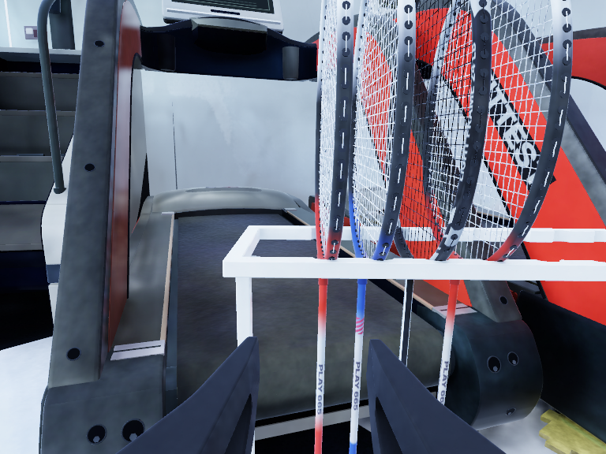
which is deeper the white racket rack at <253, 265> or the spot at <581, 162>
the spot at <581, 162>

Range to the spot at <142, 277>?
41.9 inches

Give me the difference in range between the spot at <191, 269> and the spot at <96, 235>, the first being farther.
20.0 inches

